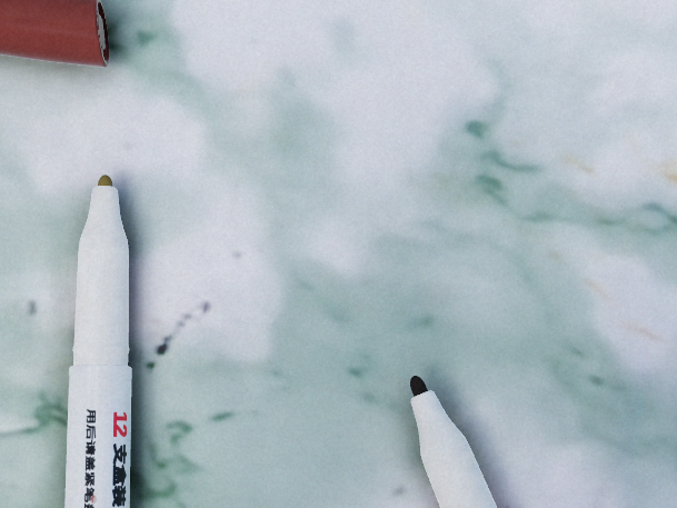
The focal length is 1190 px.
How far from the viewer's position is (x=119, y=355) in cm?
19.8

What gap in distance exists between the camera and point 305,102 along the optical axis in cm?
21.1

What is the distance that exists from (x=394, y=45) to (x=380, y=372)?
0.058 meters

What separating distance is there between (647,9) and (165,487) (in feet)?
0.387

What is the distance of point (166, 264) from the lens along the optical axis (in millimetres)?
208

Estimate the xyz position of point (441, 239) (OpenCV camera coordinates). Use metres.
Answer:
(0.018, -0.002, 0.205)

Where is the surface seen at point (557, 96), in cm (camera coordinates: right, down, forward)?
(3.8, -2.8, 20.9)

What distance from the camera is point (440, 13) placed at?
0.698 feet

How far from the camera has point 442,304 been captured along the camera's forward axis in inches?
8.01

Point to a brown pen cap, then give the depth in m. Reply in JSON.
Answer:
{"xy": [51, 18], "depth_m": 0.204}

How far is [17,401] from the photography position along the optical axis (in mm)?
205

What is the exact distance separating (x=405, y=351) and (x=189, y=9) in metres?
0.072

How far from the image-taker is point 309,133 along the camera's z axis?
0.690 ft

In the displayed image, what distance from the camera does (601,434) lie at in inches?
7.79
